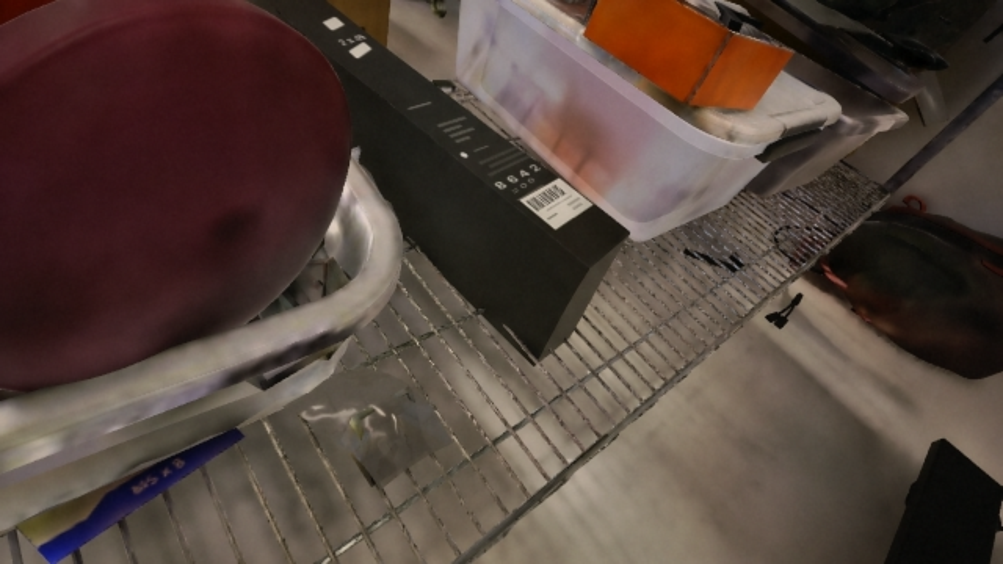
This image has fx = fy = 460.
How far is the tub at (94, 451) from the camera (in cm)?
21.9
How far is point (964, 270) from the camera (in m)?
0.756
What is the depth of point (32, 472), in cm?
18.8
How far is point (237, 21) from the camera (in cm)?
13.3
